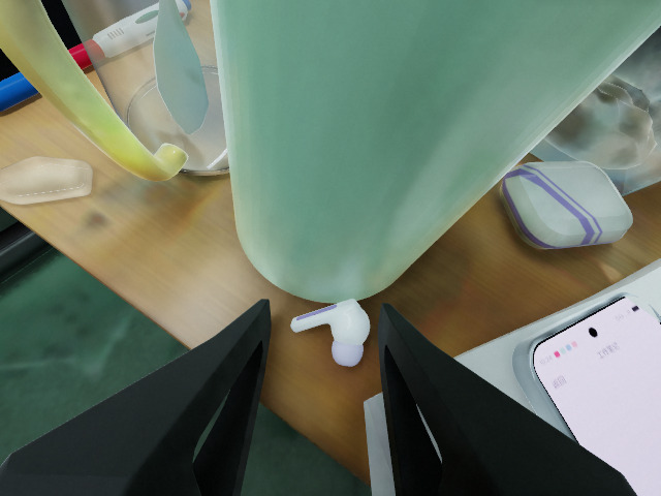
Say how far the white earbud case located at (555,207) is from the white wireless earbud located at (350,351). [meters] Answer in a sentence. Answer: Measured point to point, the white earbud case located at (555,207) and the white wireless earbud located at (350,351) are 0.119 m apart.
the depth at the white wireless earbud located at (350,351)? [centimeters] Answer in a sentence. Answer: The estimated depth of the white wireless earbud located at (350,351) from the camera is 11.5 cm.
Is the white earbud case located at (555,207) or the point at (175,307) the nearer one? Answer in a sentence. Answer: When the white earbud case located at (555,207) and the point at (175,307) are compared by distance to the camera, the closer is the point at (175,307).
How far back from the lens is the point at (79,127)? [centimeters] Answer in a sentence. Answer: Along the camera's viewing axis, the point at (79,127) is 7.7 cm out.
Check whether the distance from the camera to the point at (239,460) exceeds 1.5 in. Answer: Yes.
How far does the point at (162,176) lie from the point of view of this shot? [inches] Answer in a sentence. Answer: The distance from the camera to the point at (162,176) is 4.5 in.
